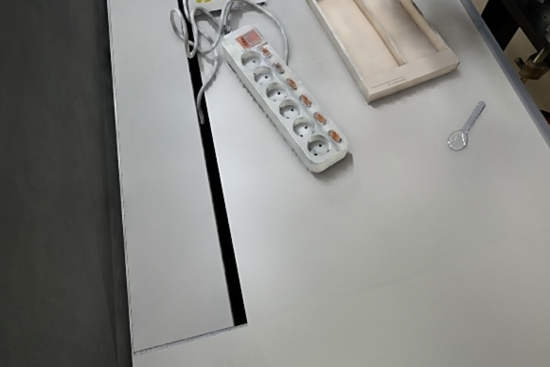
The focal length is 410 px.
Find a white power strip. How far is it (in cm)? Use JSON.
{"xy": [303, 132], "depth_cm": 69.5}
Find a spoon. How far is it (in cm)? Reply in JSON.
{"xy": [454, 138], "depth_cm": 70.1}
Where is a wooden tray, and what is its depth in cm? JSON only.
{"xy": [382, 17], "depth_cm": 83.2}
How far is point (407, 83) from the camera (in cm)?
73.9
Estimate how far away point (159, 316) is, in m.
0.594
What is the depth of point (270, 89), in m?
0.729
